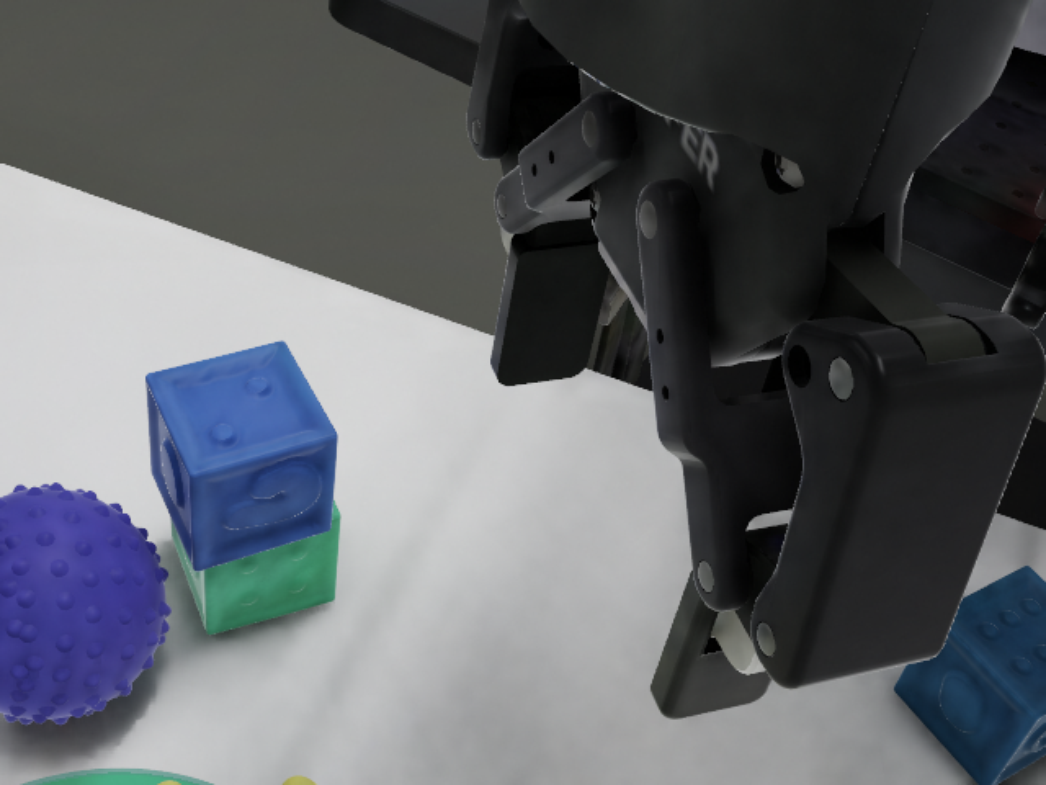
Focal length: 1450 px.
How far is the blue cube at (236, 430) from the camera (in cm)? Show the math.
Real size ~ 7.4 cm
Opposite edges: (214, 356), (273, 547)
Apparent size = sqrt((273 - 214)**2 + (547 - 356)**2) = 200 px
Depth = focal length * real size / apparent size = 1450 * 7.4 / 200 = 53.6 cm
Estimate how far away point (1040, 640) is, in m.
0.564
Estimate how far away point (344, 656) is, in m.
0.578
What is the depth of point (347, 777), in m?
0.540
